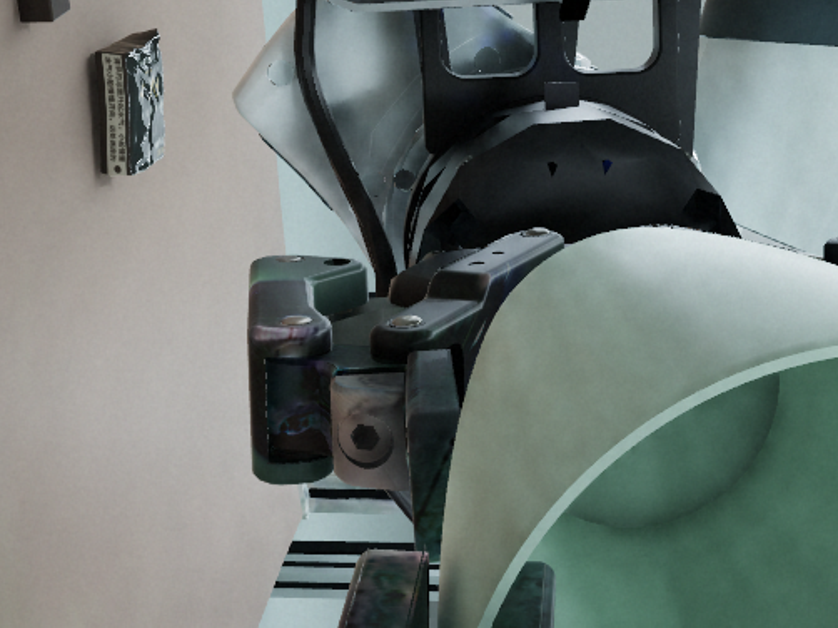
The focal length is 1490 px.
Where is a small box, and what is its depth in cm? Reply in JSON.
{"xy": [131, 134], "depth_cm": 82.3}
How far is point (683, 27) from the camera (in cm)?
37.3
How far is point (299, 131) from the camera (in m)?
0.383
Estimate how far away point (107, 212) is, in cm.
84.8
